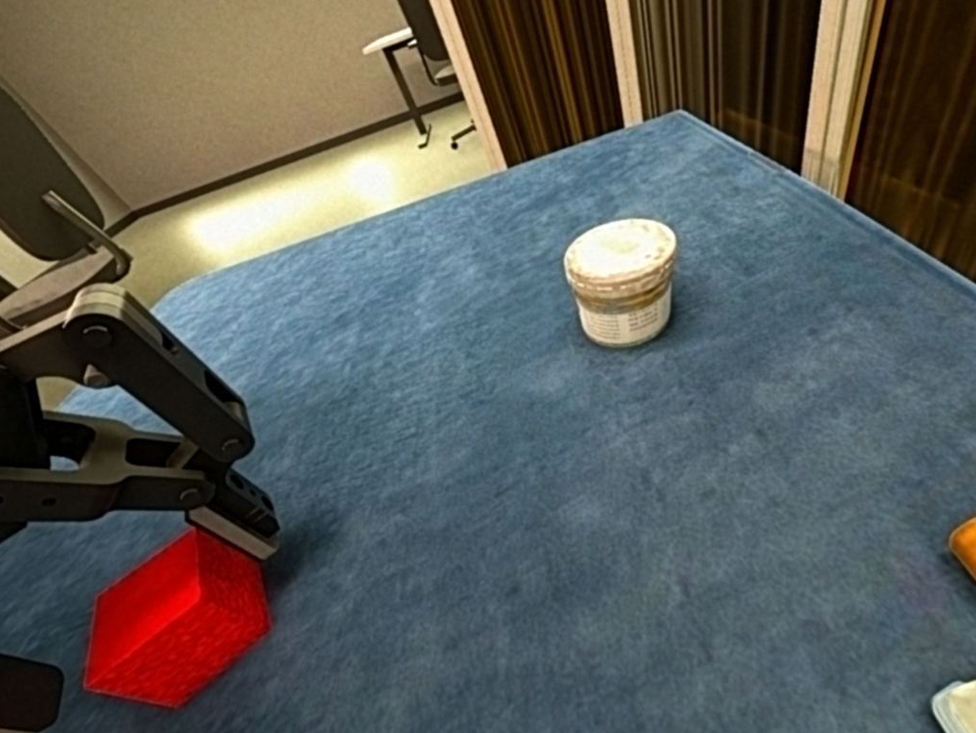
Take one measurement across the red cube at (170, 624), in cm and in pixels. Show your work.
True size ~ 4.8 cm
Endpoints: (128, 574), (214, 676)
Size in pixels = sqrt((214 - 128)**2 + (676 - 574)**2) = 133 px
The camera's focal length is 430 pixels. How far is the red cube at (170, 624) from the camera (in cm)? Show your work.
Depth = focal length * true size / size in pixels = 430 * 4.8 / 133 = 15.5 cm
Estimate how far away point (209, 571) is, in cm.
15.4
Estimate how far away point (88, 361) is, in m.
0.108
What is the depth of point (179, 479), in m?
0.131
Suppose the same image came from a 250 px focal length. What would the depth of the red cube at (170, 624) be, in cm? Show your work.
Depth = focal length * true size / size in pixels = 250 * 4.8 / 133 = 9.0 cm
